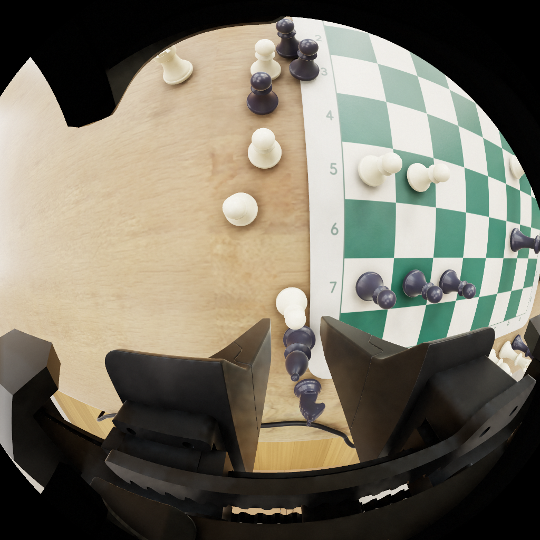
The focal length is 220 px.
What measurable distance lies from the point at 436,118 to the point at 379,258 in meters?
0.130

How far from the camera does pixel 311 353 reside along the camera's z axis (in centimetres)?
15.4

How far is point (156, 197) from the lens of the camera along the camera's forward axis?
0.131m

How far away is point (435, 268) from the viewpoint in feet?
0.455

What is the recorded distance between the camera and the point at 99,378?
0.564 feet

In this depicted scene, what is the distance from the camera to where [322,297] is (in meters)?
0.144

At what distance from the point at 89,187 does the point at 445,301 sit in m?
0.309

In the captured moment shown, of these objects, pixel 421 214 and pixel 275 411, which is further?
pixel 275 411

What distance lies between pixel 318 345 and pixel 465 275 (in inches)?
5.74

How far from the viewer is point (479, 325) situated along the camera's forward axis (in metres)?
0.153

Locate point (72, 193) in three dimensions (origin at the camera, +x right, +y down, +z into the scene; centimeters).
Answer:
(-16.9, -6.6, 12.7)

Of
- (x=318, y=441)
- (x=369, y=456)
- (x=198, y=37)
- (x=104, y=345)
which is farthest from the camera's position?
(x=318, y=441)

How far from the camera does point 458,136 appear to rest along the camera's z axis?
11.2cm

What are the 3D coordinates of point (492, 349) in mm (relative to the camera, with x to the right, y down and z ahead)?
(275, 99, 160)

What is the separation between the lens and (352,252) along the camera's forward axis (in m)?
0.137

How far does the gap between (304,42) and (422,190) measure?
12.1cm

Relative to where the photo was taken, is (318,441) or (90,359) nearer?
(90,359)

